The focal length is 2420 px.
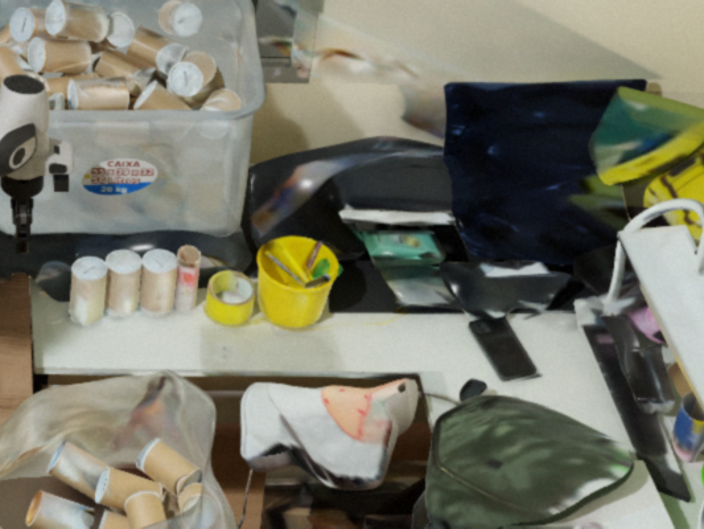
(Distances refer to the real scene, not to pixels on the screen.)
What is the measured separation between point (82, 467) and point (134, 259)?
1.526 ft

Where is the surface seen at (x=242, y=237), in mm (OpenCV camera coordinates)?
(-206, -51, 4551)

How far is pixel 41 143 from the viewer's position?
4108 millimetres

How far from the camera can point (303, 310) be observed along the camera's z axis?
4.466 m

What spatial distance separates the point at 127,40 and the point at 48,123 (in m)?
0.442

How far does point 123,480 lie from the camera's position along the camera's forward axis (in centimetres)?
408.1

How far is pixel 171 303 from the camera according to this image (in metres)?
4.486

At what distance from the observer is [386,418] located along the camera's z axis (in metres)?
4.294

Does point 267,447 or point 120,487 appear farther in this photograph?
point 267,447

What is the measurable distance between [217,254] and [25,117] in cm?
62.5

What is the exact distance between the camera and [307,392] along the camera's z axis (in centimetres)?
432.8

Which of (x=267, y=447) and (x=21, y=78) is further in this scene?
(x=267, y=447)

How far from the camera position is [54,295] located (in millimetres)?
4467

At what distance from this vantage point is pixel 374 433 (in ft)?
14.131

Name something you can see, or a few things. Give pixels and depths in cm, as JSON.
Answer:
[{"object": "white cloth", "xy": [321, 431], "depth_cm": 433.4}, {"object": "beige cylinder", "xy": [85, 286], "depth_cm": 437.8}, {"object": "cardboard tube", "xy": [173, 467], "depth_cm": 412.1}]

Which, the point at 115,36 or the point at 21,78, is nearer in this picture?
the point at 21,78

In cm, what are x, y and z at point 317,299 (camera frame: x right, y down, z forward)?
(-6.3, 6.5, 445.9)

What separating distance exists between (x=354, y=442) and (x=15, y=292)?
674mm
